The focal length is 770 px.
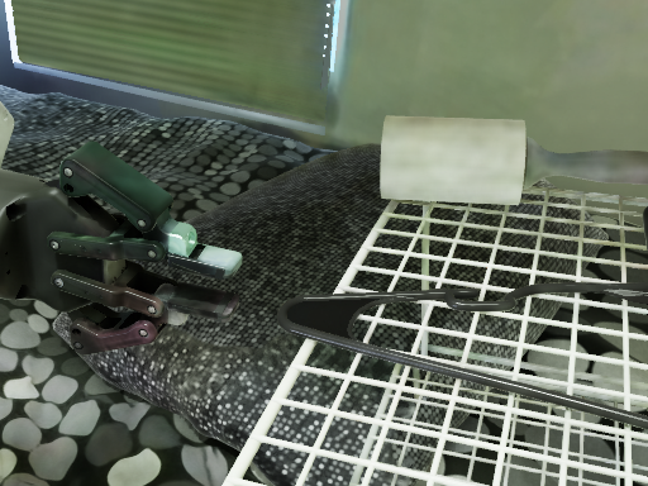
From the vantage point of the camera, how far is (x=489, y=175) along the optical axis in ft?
1.763

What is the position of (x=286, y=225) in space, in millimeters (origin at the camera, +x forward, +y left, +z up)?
(921, 45, 20)

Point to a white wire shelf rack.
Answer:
(616, 448)

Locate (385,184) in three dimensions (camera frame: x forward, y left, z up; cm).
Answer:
(55.5, -4.4, 4.2)

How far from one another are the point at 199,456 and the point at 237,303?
39.2 centimetres

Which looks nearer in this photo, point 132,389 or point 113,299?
point 113,299

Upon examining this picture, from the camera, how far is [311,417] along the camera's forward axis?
730 mm

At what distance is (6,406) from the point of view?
2.761 ft

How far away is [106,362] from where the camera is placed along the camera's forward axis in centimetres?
85.6

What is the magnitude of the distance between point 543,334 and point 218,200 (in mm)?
581

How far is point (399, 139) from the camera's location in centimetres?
54.6

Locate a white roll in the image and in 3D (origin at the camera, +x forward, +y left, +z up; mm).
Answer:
[480,163], at (536, -109, 55)

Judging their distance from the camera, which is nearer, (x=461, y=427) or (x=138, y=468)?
(x=138, y=468)

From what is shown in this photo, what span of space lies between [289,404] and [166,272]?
0.521 metres

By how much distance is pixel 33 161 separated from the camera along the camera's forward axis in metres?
1.390

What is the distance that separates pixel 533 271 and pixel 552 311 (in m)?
0.517

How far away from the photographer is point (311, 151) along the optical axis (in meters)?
1.529

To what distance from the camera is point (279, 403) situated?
377 mm

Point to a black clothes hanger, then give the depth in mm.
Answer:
(336, 319), 431 mm
